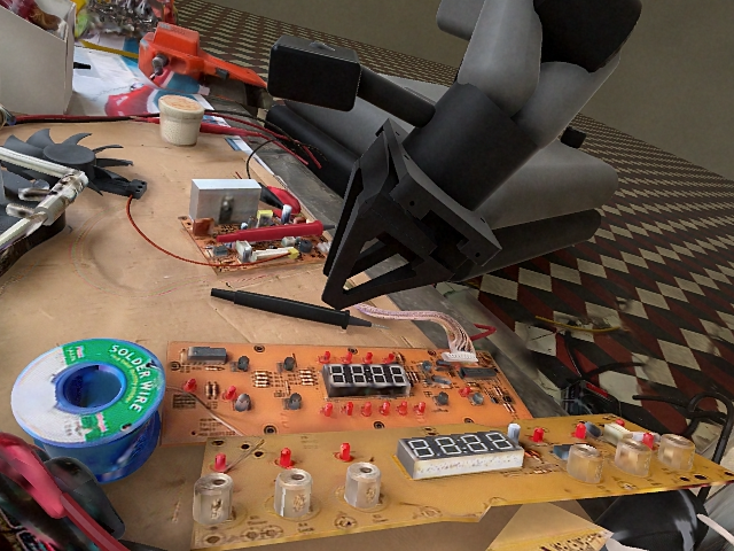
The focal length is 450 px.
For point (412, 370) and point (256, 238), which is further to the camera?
point (256, 238)

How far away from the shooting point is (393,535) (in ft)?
0.66

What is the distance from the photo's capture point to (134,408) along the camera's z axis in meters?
0.17

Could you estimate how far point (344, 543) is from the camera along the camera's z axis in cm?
19.2

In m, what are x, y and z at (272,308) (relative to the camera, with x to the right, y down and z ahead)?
(-0.063, 0.022, 0.293)

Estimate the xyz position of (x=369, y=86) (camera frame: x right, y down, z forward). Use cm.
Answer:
(0.1, -9.3, 22.0)

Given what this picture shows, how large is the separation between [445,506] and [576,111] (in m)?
0.20

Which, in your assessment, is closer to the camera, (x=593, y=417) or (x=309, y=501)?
(x=309, y=501)

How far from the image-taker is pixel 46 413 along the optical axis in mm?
162

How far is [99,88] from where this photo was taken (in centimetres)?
52.9

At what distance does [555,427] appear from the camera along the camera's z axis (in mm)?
252

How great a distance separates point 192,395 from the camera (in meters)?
0.22

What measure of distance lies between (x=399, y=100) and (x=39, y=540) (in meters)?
0.22

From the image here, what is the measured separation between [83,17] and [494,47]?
66.9 cm

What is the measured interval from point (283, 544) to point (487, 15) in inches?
10.08

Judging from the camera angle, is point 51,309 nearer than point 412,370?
Yes

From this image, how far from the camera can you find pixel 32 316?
232 millimetres
